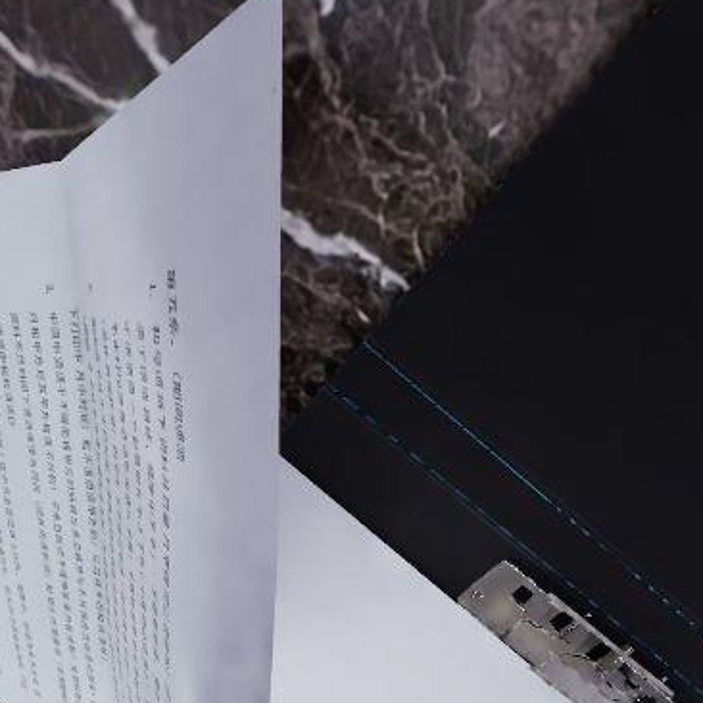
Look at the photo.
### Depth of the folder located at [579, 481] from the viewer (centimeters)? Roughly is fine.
24

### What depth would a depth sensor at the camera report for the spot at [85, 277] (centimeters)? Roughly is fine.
13

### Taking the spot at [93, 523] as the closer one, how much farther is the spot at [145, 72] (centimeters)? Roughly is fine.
4

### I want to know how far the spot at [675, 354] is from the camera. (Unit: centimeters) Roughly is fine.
23

